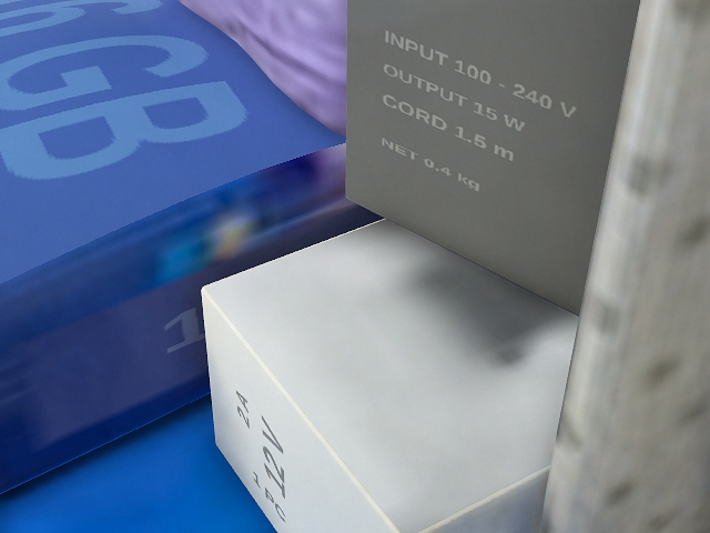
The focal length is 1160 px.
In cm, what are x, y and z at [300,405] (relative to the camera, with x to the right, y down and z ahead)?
(-1.8, 4.6, 38.4)

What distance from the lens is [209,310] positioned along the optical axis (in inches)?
16.91

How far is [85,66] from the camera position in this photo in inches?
20.48

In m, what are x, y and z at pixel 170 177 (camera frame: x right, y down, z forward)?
(-0.074, -0.036, 0.465)

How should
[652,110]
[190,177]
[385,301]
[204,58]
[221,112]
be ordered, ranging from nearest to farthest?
[652,110], [385,301], [190,177], [221,112], [204,58]

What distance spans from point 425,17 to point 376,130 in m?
0.058

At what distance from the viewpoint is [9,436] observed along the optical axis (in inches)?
17.69

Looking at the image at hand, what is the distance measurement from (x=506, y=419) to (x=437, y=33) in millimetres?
132

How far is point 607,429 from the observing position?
333 mm

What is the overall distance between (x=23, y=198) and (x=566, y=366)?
0.716 feet

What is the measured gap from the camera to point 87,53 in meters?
0.528

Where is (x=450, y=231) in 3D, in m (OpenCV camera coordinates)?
(0.036, -0.013, 0.441)

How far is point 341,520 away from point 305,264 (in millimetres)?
103

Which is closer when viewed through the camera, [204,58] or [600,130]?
[600,130]

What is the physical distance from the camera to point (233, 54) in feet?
1.779

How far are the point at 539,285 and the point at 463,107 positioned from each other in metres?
0.072

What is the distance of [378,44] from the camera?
0.417 m

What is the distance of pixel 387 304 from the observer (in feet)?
1.389

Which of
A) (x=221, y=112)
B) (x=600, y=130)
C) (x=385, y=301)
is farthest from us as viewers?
(x=221, y=112)

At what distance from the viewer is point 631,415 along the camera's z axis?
33.4cm

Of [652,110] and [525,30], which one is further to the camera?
[525,30]

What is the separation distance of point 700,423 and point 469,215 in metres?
0.120

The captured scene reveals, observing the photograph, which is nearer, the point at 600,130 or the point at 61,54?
the point at 600,130
